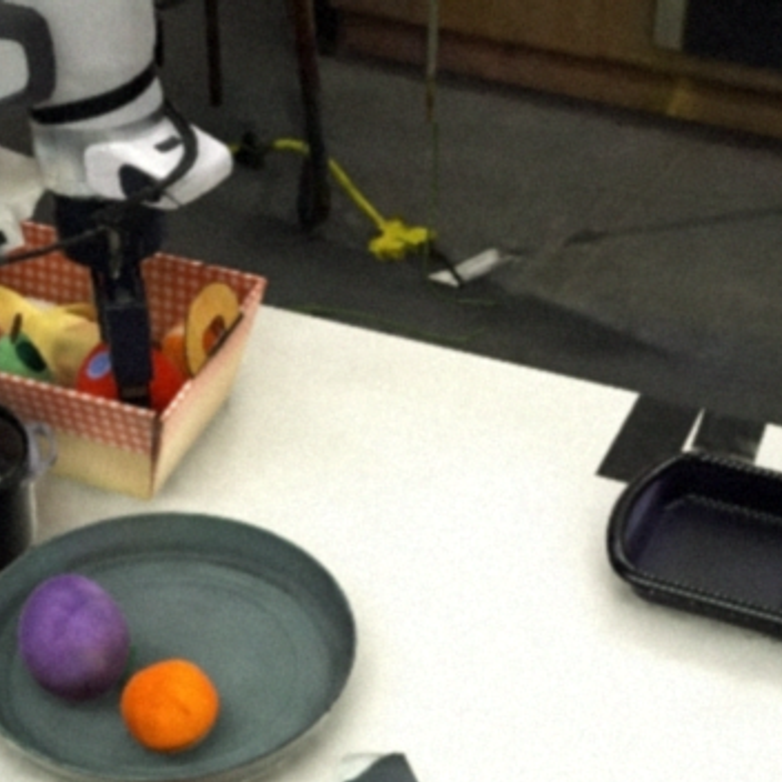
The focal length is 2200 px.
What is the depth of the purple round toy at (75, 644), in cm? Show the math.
Real size ≈ 8.2 cm
Edge pixels: (45, 582), (101, 695)
Size in the image = √((101 − 45)² + (695 − 582)²) = 126 px
Distance = focal length × real size ÷ size in the image = 2200 × 8.2 ÷ 126 = 143.2 cm
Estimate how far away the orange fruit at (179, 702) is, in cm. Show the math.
Real size ≈ 5.8 cm
Edge pixels: (129, 728), (213, 686)
Size in the image = √((213 − 129)² + (728 − 686)²) = 94 px
Distance = focal length × real size ÷ size in the image = 2200 × 5.8 ÷ 94 = 135.7 cm
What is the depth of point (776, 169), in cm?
332.8
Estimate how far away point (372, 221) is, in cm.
321.4
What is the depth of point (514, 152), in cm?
335.8
